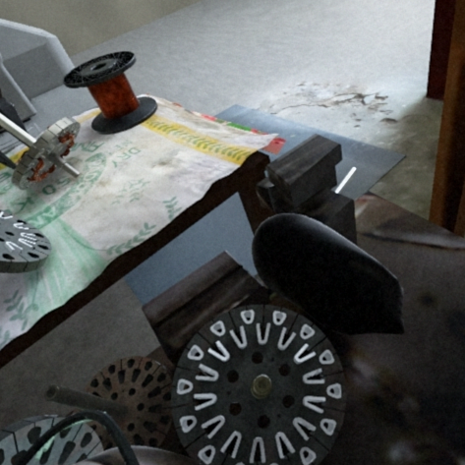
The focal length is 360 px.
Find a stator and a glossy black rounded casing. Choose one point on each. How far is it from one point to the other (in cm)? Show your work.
Stator: at (253, 390), depth ≈ 23.7 cm
Glossy black rounded casing: at (370, 302), depth ≈ 30.6 cm
Difference across the image ≈ 10.6 cm
Depth difference = 30.6 - 23.7 = 6.9 cm
Distance = sqrt(difference across the image^2 + depth difference^2) = sqrt(10.6^2 + 6.9^2) = 12.6 cm
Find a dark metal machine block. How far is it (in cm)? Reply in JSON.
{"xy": [289, 187], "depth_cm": 34.0}
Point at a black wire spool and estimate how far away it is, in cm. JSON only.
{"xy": [114, 95], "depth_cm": 59.2}
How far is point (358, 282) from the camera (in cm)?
31.5
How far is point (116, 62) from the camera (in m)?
0.584
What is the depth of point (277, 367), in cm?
26.6
